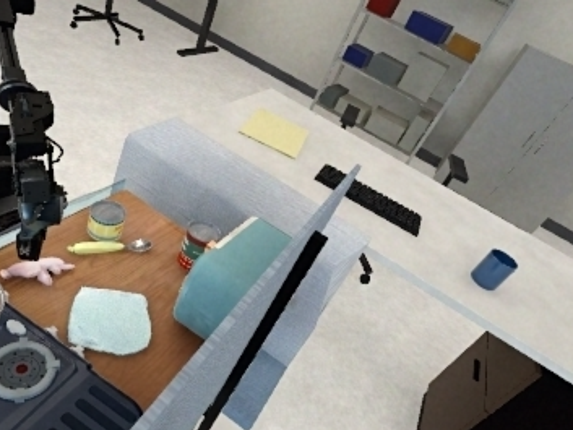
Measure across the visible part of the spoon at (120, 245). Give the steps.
Physical size: about 15.4 cm
Endpoints: (68, 248), (152, 244)
Size in the image = sqrt((152 - 68)^2 + (248 - 244)^2) = 84 px
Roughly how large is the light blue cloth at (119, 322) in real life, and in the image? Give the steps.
Physical size: about 12.5 cm
Endpoints: (70, 316), (150, 327)
Size in the image = sqrt((150 - 70)^2 + (327 - 316)^2) = 81 px
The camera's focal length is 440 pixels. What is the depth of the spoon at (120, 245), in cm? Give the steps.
Depth = focal length * physical size / size in the image = 440 * 15.4 / 84 = 80.7 cm
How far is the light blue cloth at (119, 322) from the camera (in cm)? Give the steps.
Depth = focal length * physical size / size in the image = 440 * 12.5 / 81 = 67.9 cm
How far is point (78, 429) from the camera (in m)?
0.516
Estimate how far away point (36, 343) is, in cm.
57.0
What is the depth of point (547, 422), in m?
1.194
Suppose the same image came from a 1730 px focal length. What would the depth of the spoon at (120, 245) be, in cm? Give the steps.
Depth = focal length * physical size / size in the image = 1730 * 15.4 / 84 = 317.2 cm
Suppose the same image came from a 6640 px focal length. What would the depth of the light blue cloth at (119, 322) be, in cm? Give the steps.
Depth = focal length * physical size / size in the image = 6640 * 12.5 / 81 = 1024.7 cm
